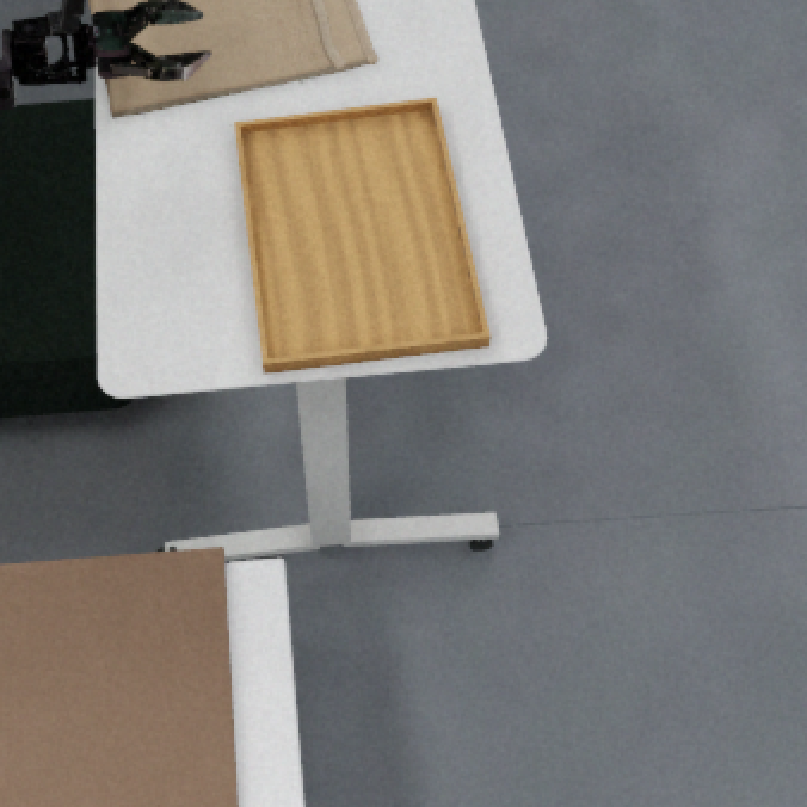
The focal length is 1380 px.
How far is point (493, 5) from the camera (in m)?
3.253
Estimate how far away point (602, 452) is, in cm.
260.1
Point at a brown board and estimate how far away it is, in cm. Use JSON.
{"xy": [39, 750], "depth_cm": 190.4}
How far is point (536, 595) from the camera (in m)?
2.459
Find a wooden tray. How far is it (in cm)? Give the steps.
Position in the image: (342, 263)
Edges: (255, 246), (455, 221)
Span in the image = √((455 − 255)² + (246 − 221)²) = 202 px
Actual span ≈ 28.2 cm
Distance from the camera = focal length × actual span ÷ span in the image = 1380 × 28.2 ÷ 202 = 192.7 cm
